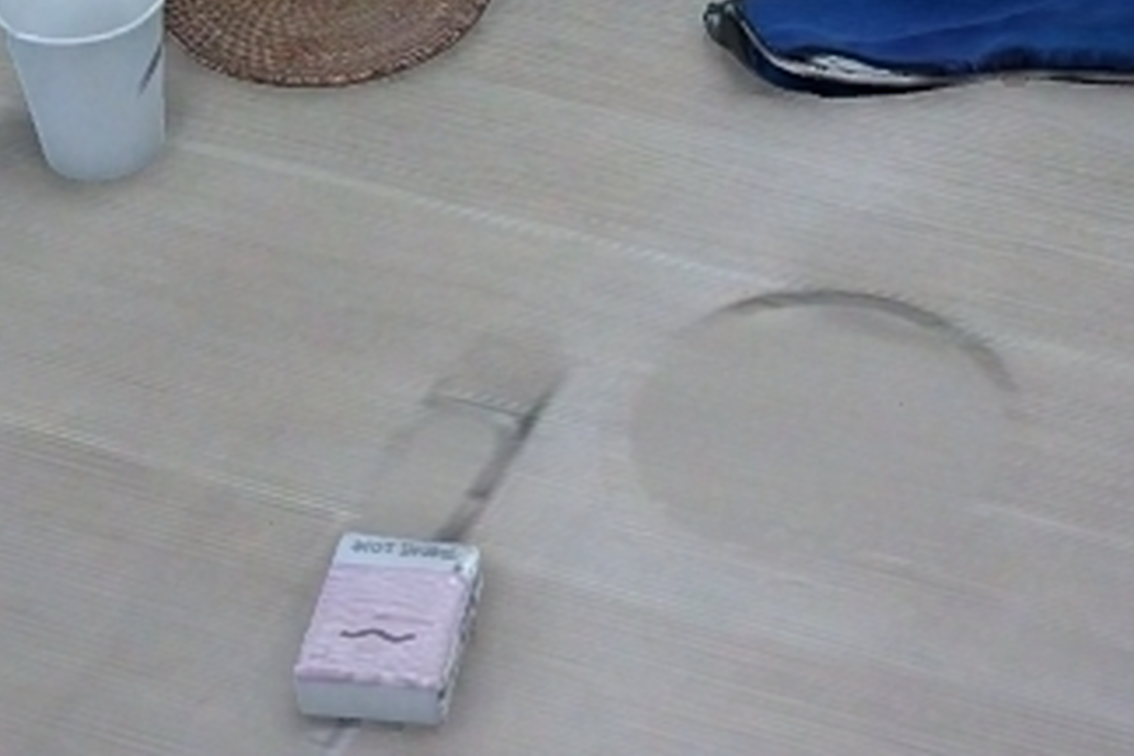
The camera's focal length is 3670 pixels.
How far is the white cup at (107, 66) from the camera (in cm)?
155.8
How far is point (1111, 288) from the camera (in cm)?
149.5
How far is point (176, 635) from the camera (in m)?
1.358
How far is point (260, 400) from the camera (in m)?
1.465
